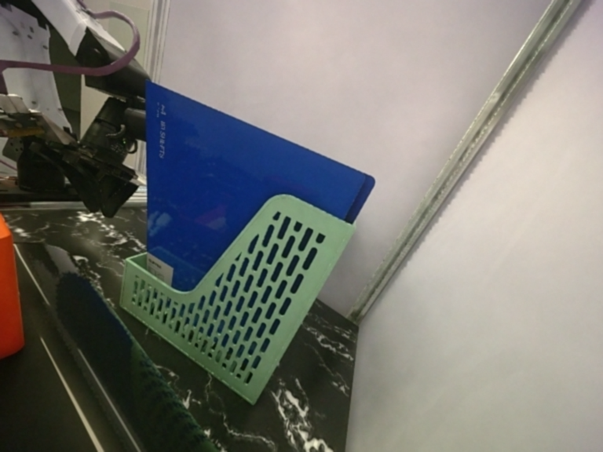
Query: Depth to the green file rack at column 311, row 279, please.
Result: Approximately 6.8 inches
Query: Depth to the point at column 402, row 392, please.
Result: Approximately 8.4 inches
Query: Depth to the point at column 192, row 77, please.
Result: Approximately 23.6 inches
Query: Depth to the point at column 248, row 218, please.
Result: Approximately 7.7 inches
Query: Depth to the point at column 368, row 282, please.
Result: Approximately 18.2 inches
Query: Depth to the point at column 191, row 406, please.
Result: Approximately 8.3 inches
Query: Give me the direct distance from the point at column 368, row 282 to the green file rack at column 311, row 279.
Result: Approximately 13.7 inches
